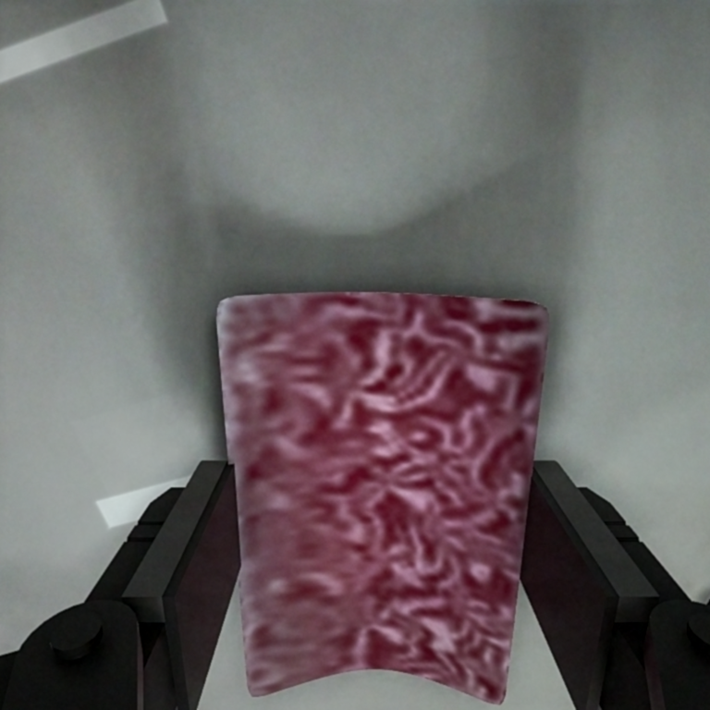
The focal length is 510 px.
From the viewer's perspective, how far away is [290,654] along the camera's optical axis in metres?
0.109

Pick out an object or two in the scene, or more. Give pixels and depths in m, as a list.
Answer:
- pink marbled block [345, 553]: 0.106 m

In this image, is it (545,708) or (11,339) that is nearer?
(11,339)

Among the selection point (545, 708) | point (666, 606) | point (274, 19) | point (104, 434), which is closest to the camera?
point (666, 606)

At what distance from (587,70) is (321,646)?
12.3cm

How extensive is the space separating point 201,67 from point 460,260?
0.180 ft

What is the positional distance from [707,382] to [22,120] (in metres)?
0.136

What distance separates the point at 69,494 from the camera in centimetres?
11.0

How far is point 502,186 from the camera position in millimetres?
90

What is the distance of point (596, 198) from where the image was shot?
0.090 metres

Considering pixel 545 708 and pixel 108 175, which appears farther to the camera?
pixel 545 708

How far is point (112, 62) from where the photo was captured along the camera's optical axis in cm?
8.4

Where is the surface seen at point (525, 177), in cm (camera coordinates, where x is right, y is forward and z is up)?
(3.0, 8.9, 3.1)

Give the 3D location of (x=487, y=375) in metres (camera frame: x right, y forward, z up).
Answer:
(0.023, 0.088, -0.004)

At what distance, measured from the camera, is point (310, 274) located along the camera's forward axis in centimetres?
9.5

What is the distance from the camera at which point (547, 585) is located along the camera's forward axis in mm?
82

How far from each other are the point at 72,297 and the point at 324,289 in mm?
48

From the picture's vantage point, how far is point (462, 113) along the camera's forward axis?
3.39 inches
